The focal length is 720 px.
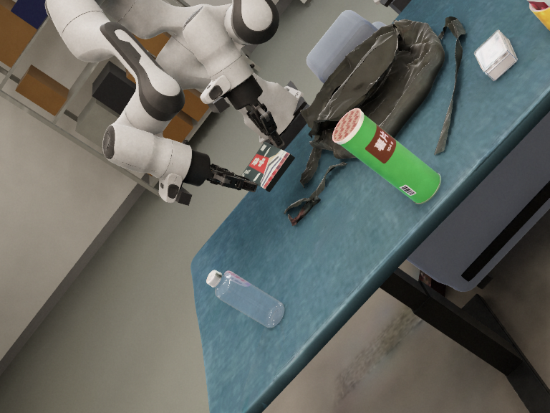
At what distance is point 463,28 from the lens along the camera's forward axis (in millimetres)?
1513

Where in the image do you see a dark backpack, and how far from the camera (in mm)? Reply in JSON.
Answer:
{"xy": [401, 69], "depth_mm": 1581}

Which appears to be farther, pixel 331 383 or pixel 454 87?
pixel 331 383

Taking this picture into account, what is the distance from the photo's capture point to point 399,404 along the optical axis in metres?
2.227

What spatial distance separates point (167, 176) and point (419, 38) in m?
0.635

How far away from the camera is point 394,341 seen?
7.904 ft

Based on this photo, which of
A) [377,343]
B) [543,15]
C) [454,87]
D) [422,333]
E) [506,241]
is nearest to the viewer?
[543,15]

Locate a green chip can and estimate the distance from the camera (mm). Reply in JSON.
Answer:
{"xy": [389, 149], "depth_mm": 1237}

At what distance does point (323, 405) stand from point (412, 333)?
16.85 inches

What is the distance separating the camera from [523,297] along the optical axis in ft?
6.776

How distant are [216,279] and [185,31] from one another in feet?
1.784

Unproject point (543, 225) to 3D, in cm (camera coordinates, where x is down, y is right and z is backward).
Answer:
(5.6, 79.8, -215.2)

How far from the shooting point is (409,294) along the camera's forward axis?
1.748 metres

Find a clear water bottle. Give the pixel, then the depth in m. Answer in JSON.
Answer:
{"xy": [259, 301], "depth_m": 1.440}

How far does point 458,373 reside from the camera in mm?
2103

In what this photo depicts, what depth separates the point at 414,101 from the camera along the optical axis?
4.820ft

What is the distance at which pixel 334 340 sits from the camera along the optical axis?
2.686m

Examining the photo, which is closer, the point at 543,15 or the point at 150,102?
the point at 543,15

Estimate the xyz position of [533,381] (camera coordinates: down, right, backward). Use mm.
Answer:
(445, 657, -1844)

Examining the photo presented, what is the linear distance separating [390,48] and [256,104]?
0.319m
